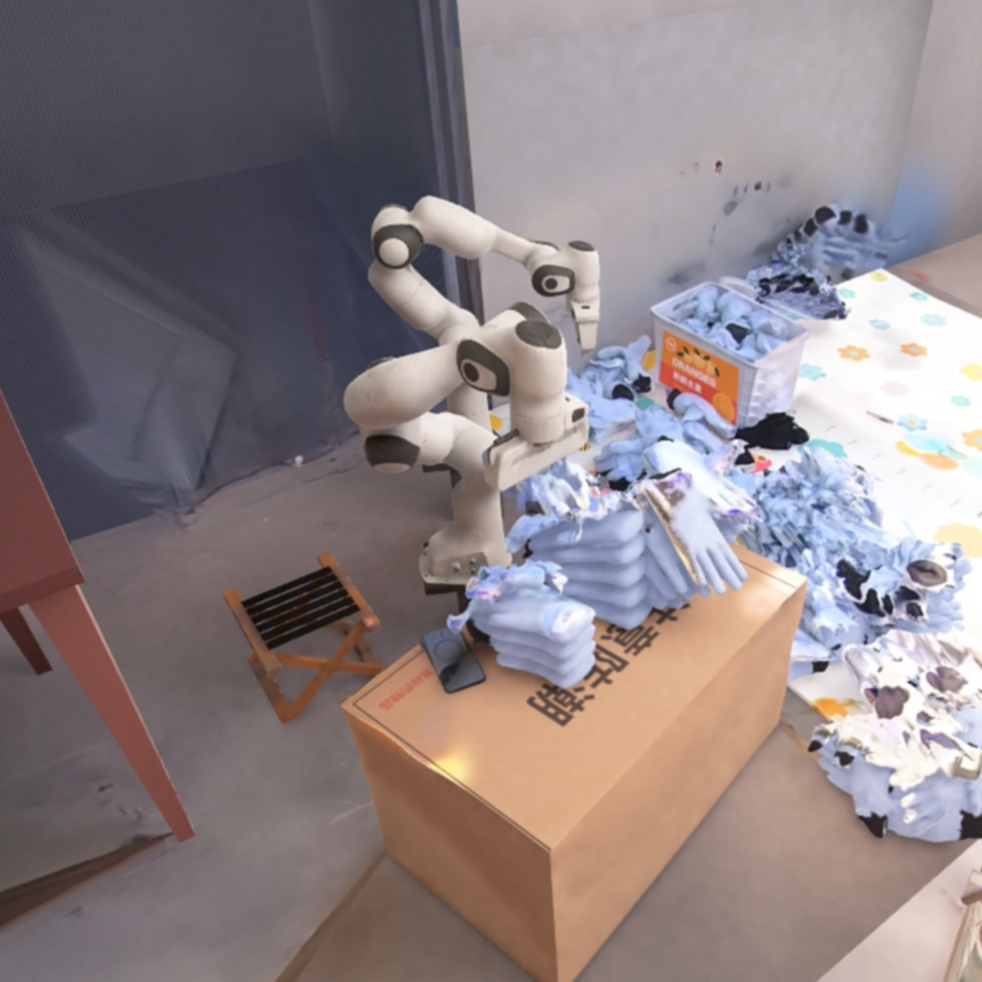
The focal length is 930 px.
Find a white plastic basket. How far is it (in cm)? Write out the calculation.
Pixel: (699, 366)
Endpoints: (654, 317), (794, 388)
Span in pixels = √((794 - 654)² + (388 - 317)²) = 157 px
True span ≈ 53.0 cm
Depth = focal length × true span / span in pixels = 930 × 53.0 / 157 = 313.9 cm
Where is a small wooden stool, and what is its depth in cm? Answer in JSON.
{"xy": [297, 614], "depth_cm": 211.3}
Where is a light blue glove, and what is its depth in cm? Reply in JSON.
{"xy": [547, 494], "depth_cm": 149.3}
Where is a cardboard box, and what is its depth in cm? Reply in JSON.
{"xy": [495, 817], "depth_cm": 143.3}
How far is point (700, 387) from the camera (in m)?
3.148
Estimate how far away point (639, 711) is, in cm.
158.9
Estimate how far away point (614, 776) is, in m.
1.482
